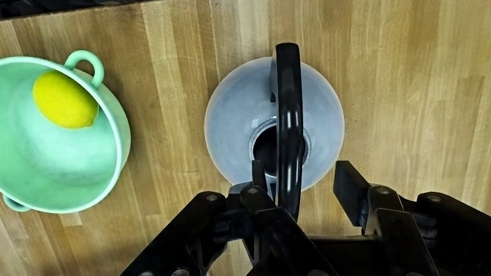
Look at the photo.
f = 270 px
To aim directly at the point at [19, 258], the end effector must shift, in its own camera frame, down.
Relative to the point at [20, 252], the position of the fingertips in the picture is higher.
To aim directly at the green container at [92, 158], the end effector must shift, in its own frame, down.
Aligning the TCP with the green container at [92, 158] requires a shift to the left.
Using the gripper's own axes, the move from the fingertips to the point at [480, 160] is 0.23 m right, 0.04 m down and 0.14 m forward.
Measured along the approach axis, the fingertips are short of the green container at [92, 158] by 0.13 m.
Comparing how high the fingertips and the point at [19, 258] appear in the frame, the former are higher.
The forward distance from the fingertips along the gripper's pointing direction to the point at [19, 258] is 0.13 m.
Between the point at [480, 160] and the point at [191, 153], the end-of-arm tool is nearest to the point at [191, 153].
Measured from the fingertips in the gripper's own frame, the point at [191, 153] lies 0.09 m left, 0.04 m down and 0.14 m forward.
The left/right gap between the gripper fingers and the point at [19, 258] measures 0.35 m left.
